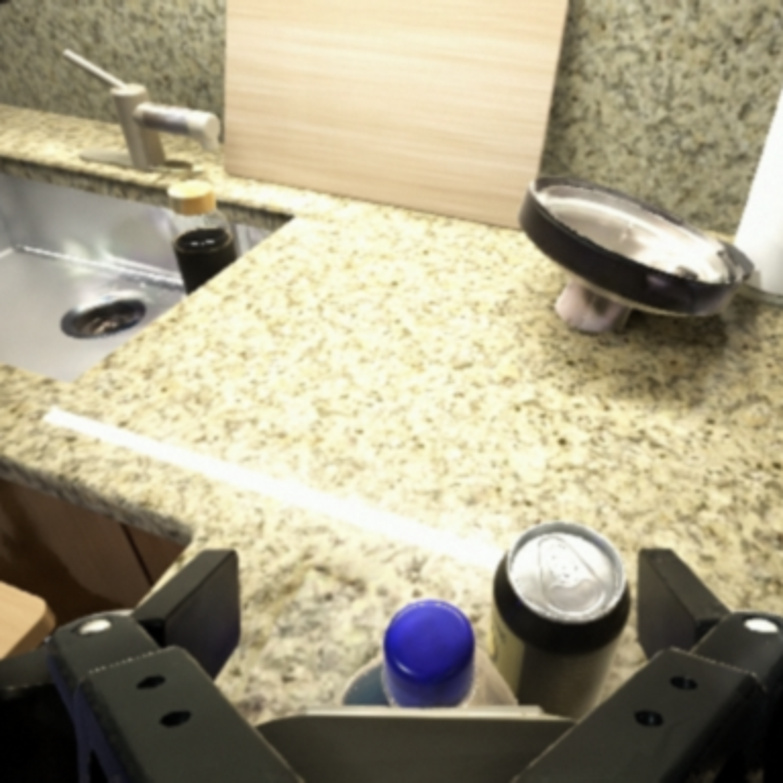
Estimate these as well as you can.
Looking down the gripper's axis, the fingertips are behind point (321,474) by 0.35 m.
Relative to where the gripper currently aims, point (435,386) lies 0.02 m to the left and 0.01 m up.
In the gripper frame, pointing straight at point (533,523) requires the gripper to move down.
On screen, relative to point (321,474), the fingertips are lower.
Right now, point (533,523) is 0.33 m from the gripper tips.
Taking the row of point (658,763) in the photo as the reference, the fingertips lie above it.
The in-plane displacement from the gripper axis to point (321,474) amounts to 0.11 m to the left and 0.05 m down.
